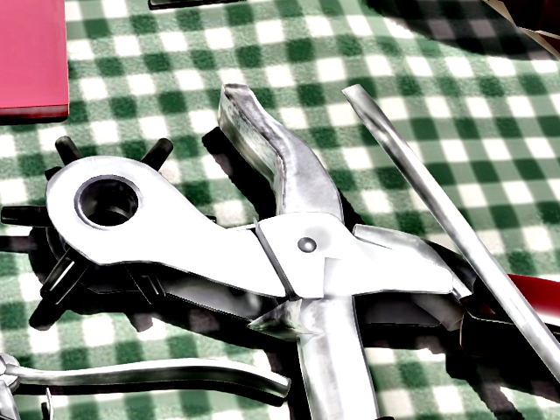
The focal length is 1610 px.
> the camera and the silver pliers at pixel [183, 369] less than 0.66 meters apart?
yes
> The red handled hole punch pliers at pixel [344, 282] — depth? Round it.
approx. 0.43 meters
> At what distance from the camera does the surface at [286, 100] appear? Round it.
approx. 0.49 meters
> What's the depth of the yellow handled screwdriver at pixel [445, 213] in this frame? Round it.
approx. 0.44 meters
